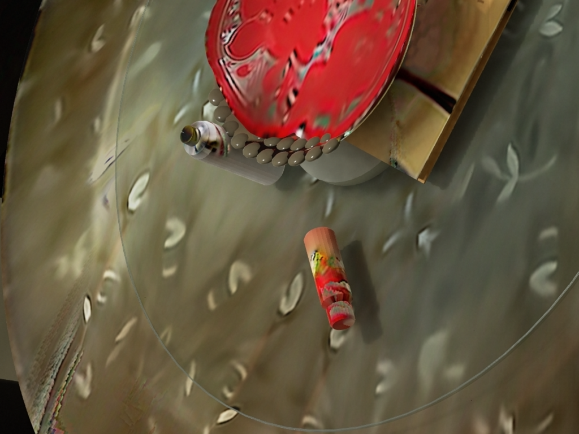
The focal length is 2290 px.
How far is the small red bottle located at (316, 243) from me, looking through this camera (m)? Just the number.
2.67
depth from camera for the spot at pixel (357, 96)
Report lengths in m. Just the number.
2.60
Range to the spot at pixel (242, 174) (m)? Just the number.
2.76
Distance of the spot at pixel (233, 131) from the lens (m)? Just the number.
2.72
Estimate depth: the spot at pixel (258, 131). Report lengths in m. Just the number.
2.70
